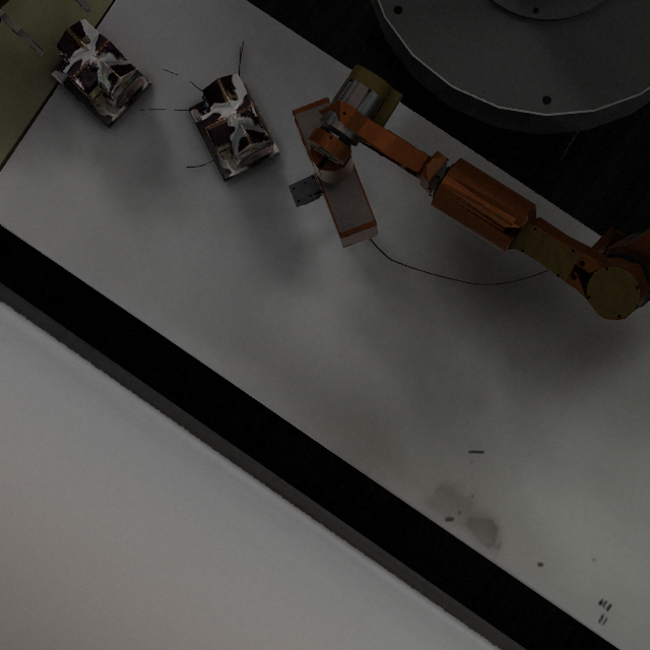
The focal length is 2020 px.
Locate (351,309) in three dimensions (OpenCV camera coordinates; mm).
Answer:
(32, -19, 2431)

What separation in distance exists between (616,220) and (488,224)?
3.746ft

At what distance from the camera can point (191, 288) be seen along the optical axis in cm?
244.3

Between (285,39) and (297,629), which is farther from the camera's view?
(285,39)

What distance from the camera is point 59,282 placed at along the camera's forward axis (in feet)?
10.523

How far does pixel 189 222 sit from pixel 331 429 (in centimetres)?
30.5

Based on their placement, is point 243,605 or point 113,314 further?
point 113,314

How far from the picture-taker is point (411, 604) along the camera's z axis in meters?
2.067

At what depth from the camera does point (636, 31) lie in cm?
284.3

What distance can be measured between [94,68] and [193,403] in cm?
92.8

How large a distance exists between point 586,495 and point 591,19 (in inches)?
30.73

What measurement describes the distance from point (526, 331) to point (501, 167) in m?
0.814

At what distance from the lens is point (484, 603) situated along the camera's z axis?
3128 millimetres

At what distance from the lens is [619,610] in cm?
238.3

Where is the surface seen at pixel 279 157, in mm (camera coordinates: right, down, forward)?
(-55, -203, 2453)

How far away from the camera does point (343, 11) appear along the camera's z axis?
3.225 meters

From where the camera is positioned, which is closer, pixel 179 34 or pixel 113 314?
pixel 179 34

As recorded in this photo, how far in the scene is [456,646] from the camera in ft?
6.147

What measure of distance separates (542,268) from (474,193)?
0.375m

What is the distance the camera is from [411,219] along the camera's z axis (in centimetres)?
243.8

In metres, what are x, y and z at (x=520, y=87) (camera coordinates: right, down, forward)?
(0.276, -0.335, 2.844)

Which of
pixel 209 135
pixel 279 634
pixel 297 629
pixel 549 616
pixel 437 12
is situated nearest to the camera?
pixel 279 634

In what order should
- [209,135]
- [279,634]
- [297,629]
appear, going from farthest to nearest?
[209,135]
[297,629]
[279,634]
